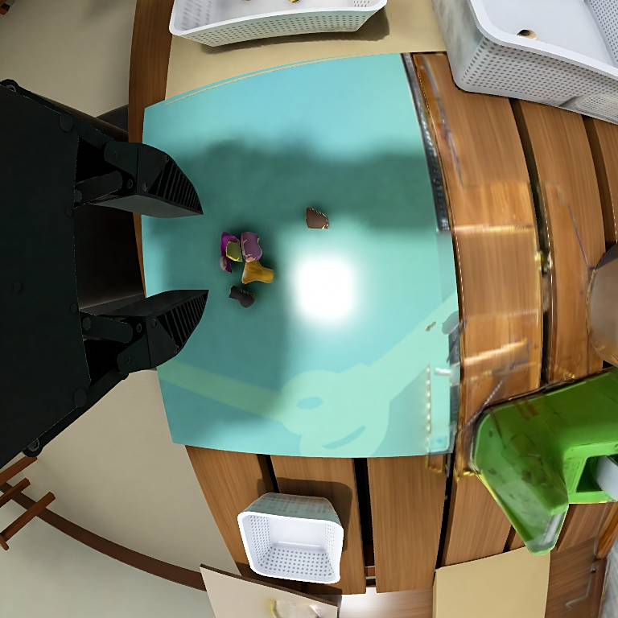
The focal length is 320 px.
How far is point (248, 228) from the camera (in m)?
0.20
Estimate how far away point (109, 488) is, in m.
0.89
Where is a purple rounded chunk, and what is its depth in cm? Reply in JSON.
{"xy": [249, 249], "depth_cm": 19.1}
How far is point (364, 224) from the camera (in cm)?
19.1
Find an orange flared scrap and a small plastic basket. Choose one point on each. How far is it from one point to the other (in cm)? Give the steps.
Orange flared scrap: at (253, 270), depth ~ 19.3 cm
Small plastic basket: at (283, 552), depth ~ 23.8 cm
Offset in the image plane ~ 25.0 cm
Depth offset = 23.8 - 19.3 = 4.5 cm
Distance = sqrt(offset in the image plane**2 + depth offset**2) = sqrt(25.0**2 + 4.5**2) = 25.4 cm
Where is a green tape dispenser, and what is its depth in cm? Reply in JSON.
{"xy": [552, 447], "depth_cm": 14.8}
